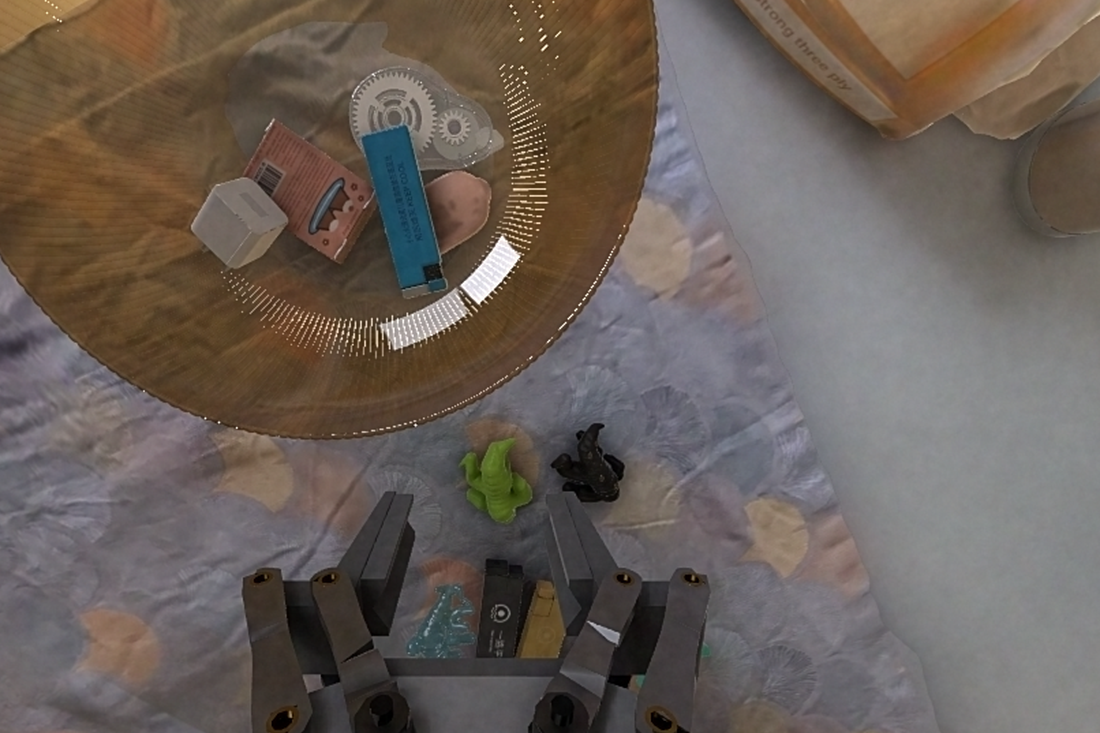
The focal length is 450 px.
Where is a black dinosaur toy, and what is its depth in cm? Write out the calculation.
Location: (595, 487)
Endpoints: (577, 446), (606, 502)
Apparent span = √((606 - 577)² + (502 - 446)²) = 63 px
Physical span ≈ 3.8 cm
Depth = focal length · physical span / apparent span = 450 · 3.8 / 63 = 27.1 cm
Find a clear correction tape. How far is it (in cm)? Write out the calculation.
Location: (407, 90)
Endpoints: (349, 102), (503, 140)
Apparent span = √((503 - 349)² + (140 - 102)²) = 159 px
Physical span ≈ 7.9 cm
Depth = focal length · physical span / apparent span = 450 · 7.9 / 159 = 22.4 cm
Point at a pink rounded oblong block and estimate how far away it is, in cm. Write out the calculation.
Location: (452, 190)
Endpoints: (453, 172), (469, 237)
Apparent span = √((469 - 453)² + (237 - 172)²) = 67 px
Physical span ≈ 3.3 cm
Depth = focal length · physical span / apparent span = 450 · 3.3 / 67 = 22.2 cm
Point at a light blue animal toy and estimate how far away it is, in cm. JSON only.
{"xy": [440, 642], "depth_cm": 26.3}
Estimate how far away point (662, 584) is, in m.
0.131
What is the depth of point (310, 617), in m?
0.124
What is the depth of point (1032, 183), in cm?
24.6
